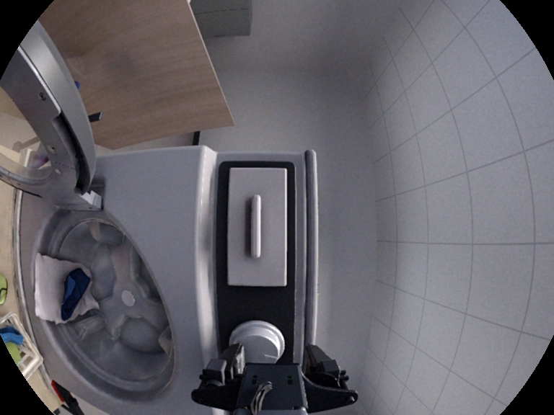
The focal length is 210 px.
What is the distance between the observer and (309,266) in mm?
177

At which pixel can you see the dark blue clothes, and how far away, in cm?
(77, 279), 22.0 cm

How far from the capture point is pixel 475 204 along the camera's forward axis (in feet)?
3.83

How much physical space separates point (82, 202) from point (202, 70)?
689 millimetres

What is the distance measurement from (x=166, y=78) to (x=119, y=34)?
289 millimetres

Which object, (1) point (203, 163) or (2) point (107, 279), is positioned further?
(2) point (107, 279)

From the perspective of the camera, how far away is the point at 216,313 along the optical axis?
16.9cm

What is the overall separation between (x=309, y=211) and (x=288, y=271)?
0.06 m

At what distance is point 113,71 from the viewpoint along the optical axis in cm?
45.6

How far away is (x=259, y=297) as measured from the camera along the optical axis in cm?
17.1

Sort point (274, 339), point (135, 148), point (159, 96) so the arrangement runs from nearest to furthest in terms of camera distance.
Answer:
point (274, 339) < point (159, 96) < point (135, 148)

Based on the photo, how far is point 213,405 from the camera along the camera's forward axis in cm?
8.2

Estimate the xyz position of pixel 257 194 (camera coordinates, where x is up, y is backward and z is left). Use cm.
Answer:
(1.1, -17.7, 1.6)

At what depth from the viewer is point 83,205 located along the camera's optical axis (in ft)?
0.48

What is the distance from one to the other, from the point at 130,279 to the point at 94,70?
0.71 metres

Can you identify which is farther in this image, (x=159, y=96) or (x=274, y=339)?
(x=159, y=96)

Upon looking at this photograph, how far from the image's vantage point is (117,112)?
0.73m

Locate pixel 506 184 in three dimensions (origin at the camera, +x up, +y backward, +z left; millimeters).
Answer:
(167, -845, -1636)
